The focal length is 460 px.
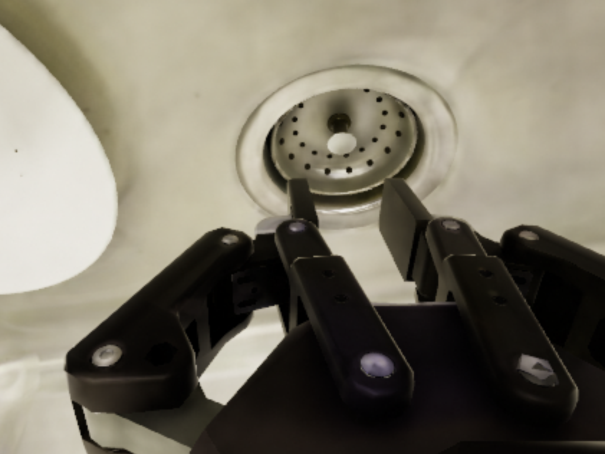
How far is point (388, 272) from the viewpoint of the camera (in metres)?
0.317

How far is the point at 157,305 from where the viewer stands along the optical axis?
94mm

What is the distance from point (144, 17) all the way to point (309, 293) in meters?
0.142

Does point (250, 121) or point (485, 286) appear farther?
point (250, 121)

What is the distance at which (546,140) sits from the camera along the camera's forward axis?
0.239 meters

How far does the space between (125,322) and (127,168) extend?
0.553ft

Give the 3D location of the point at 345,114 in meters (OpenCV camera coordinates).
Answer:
(0.024, -0.064, 0.263)

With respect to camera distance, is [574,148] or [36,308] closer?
[574,148]

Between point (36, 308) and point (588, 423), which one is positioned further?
point (36, 308)

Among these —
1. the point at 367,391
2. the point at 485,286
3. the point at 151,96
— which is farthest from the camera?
the point at 151,96

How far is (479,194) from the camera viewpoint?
0.883 feet

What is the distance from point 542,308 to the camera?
0.136 metres

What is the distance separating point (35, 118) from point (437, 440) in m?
0.198

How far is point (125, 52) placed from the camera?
186mm

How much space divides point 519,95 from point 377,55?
0.229 feet

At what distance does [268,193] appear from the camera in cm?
26.6

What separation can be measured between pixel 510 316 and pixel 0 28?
0.581ft

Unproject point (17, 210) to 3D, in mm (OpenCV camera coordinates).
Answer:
(-160, -9, 243)

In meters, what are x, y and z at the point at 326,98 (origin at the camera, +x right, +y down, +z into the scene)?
(0.013, -0.071, 0.254)

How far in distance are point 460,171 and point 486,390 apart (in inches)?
7.53

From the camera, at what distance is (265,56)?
195 mm

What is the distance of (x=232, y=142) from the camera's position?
0.233m

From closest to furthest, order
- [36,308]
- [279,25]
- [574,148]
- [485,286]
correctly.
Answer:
[485,286]
[279,25]
[574,148]
[36,308]
